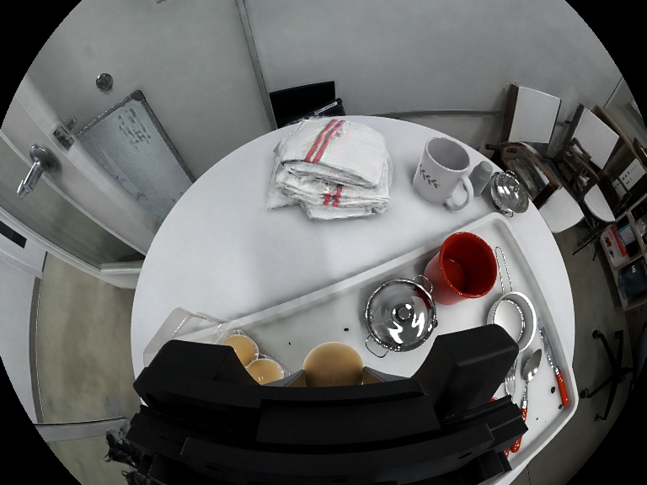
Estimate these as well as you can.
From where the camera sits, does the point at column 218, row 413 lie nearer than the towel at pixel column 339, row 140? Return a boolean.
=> True
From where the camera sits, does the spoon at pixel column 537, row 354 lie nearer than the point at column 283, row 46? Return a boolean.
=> True
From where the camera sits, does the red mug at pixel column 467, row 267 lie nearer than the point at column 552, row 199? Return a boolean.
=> True
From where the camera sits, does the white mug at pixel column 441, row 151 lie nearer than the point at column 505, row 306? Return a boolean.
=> False
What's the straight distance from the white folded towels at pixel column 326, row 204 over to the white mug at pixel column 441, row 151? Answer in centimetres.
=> Roughly 23.3 cm.
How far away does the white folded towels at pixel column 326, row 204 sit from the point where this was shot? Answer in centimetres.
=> Roughly 36.2 cm.
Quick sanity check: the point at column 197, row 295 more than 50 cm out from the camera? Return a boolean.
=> False
